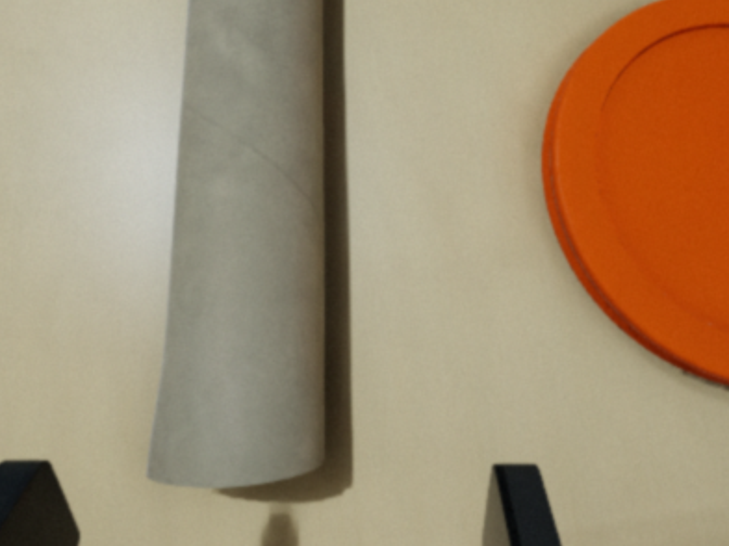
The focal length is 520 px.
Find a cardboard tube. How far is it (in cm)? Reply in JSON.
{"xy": [219, 299], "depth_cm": 13.8}
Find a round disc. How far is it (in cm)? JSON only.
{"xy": [709, 199], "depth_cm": 19.3}
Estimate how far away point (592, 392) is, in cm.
18.3
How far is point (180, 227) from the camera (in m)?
0.149
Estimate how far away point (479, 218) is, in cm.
19.6
